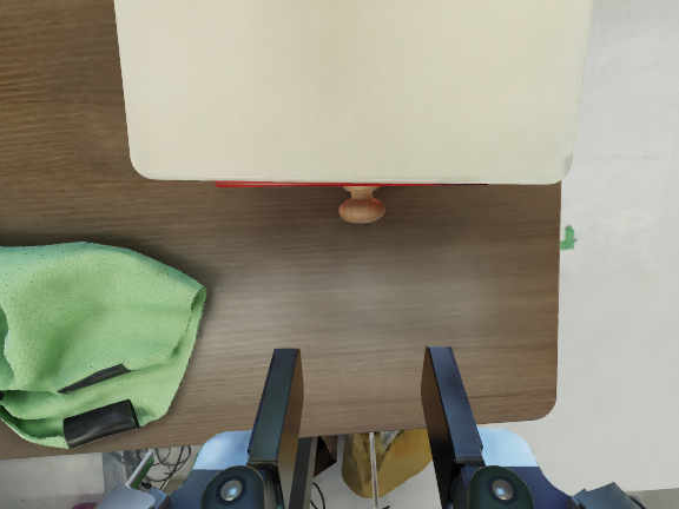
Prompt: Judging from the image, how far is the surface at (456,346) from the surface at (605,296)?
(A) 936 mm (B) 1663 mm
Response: A

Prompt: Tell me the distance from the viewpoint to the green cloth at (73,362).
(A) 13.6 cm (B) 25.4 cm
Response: B

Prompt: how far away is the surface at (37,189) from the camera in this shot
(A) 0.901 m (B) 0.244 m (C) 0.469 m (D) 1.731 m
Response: B

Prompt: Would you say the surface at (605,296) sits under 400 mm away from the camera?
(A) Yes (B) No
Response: B

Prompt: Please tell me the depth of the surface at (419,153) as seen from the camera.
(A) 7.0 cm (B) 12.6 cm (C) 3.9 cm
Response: B

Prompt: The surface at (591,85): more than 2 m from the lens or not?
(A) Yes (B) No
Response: B

